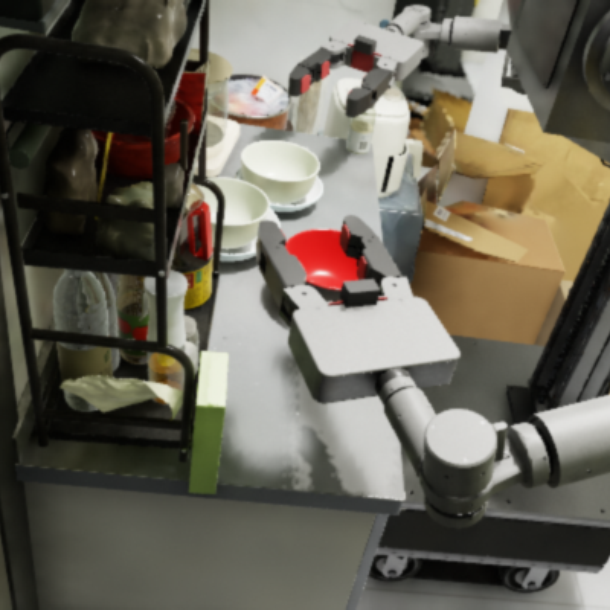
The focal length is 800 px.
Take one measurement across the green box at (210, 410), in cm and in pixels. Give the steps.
Actual size ≈ 18.4 cm
Edges: (203, 494), (215, 352)
Apparent size = sqrt((215 - 203)^2 + (494 - 352)^2) = 143 px
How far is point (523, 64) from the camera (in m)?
1.303
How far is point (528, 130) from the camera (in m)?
2.413
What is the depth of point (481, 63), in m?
2.275
